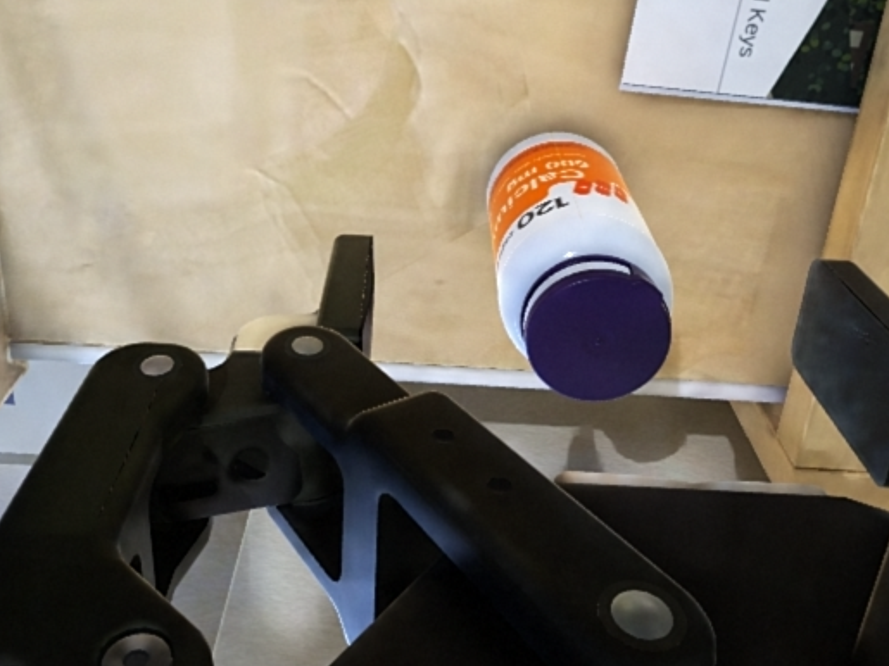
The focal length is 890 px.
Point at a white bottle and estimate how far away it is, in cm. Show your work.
Pixel: (537, 209)
Endpoints: (493, 255), (643, 219)
Span in the image = √((643 − 493)² + (255 − 219)²) = 154 px
Actual span ≈ 4.6 cm
Distance from the camera = focal length × actual span / span in the image = 890 × 4.6 / 154 = 26.6 cm
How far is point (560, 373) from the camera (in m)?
0.242
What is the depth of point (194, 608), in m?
0.413
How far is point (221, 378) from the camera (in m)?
0.118
